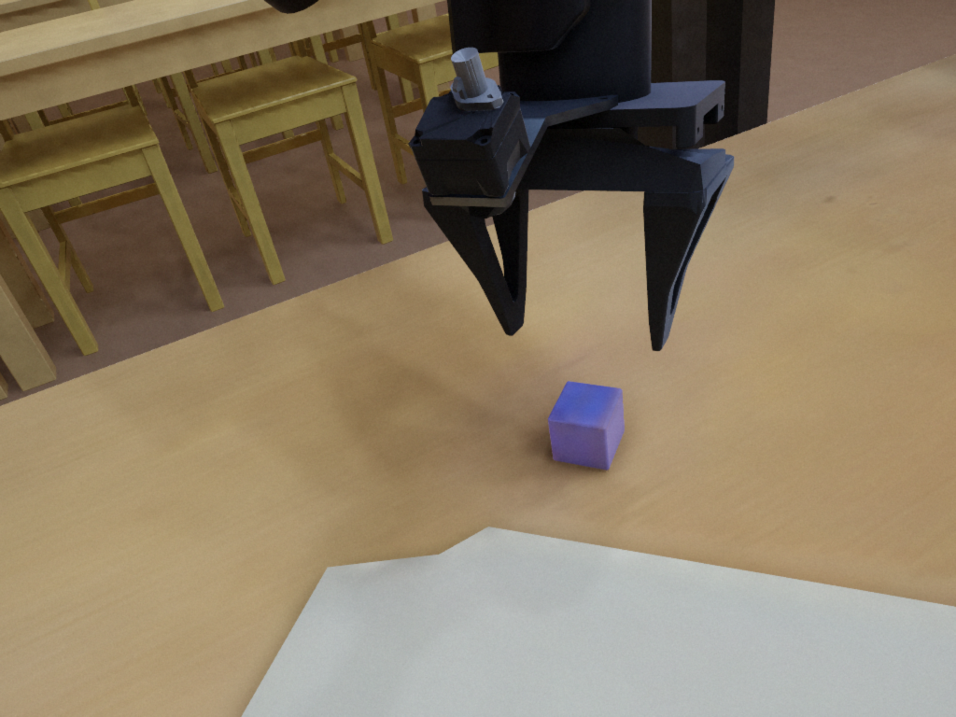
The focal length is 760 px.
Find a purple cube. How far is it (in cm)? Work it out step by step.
Position in the image: (575, 414)
Edges: (580, 464), (592, 384)
Apparent size = √((592 - 580)² + (464 - 384)²) = 81 px
Actual size ≈ 3.9 cm
Depth = focal length × actual size / apparent size = 760 × 3.9 / 81 = 36.6 cm
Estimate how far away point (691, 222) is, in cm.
26.2
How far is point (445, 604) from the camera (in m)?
0.307
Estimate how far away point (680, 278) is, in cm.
31.3
